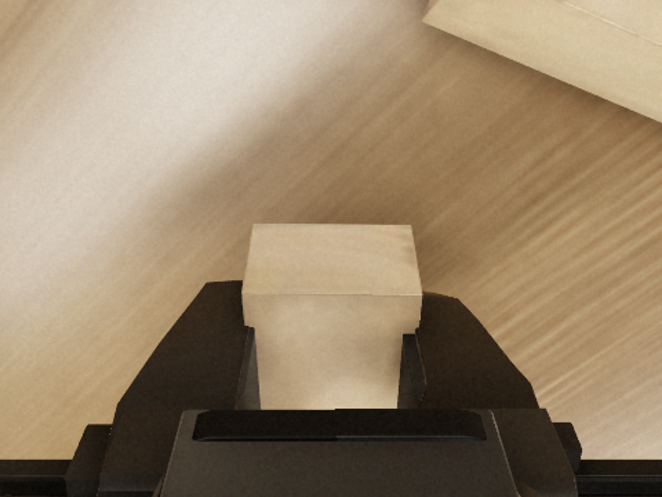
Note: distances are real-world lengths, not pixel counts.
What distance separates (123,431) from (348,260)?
0.148ft

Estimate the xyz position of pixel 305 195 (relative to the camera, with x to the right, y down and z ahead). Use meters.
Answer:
(-0.006, -0.012, 0.156)

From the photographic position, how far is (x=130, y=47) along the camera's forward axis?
141 mm

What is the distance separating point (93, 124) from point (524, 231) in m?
0.10

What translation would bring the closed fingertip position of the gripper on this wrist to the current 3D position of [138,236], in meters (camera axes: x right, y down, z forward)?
(-0.045, -0.018, 0.028)

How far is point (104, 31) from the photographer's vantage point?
0.14 metres

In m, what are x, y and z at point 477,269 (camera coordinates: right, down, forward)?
(0.035, 0.005, 0.164)

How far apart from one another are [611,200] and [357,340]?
0.08 m

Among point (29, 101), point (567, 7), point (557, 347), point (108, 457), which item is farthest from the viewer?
point (557, 347)

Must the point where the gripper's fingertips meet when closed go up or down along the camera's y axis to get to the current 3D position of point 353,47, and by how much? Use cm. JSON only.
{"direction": "up", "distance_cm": 5.6}

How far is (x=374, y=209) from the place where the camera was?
157 millimetres

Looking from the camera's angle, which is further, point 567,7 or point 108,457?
point 567,7

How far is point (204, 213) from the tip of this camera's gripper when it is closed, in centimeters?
4.5

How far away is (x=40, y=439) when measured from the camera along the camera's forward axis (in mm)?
192

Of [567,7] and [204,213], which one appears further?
[204,213]

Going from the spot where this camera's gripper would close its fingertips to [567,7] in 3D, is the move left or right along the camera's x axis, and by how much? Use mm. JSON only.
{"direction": "right", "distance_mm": 39}

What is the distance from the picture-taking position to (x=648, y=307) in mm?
168

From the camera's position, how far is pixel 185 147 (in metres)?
0.15

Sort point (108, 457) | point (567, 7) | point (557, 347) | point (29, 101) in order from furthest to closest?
1. point (557, 347)
2. point (29, 101)
3. point (567, 7)
4. point (108, 457)

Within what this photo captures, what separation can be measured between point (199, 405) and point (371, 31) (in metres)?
0.08

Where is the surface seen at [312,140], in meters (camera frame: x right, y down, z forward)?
(-0.004, -0.023, 0.149)

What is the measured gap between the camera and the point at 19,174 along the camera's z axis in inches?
6.09

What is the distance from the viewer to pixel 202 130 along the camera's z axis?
0.15 m

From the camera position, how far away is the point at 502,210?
156 mm

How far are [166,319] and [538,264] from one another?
9.1 cm

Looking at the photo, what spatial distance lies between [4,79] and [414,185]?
0.09 metres

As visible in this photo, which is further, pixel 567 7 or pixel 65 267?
pixel 65 267
